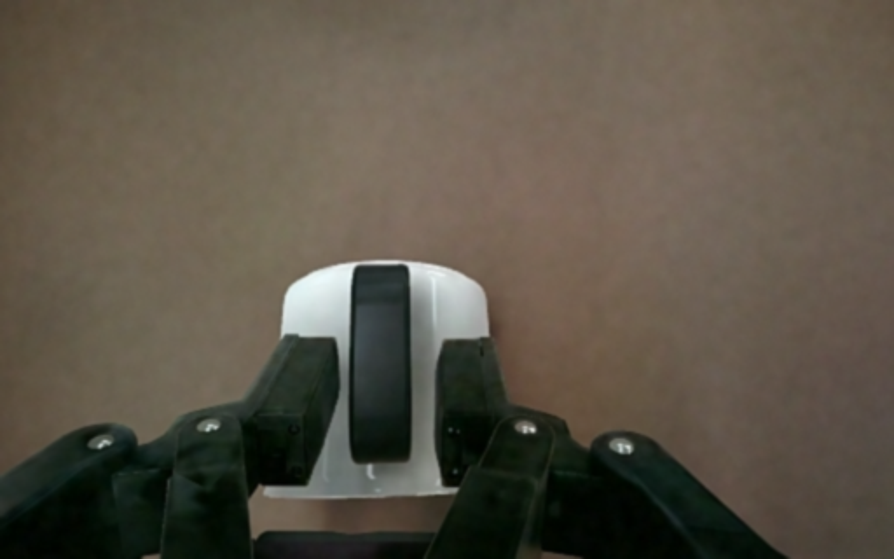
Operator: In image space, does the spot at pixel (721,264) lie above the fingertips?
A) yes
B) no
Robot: A
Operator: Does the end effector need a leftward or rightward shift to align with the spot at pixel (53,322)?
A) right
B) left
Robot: B
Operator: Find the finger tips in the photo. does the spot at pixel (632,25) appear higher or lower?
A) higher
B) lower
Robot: A
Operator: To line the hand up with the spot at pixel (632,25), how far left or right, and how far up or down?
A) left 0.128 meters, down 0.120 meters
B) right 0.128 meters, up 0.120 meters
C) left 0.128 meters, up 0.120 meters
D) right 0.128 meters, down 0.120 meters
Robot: B
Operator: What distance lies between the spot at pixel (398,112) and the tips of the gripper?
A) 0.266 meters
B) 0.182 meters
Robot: B
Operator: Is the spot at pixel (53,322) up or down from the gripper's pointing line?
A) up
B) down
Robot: B
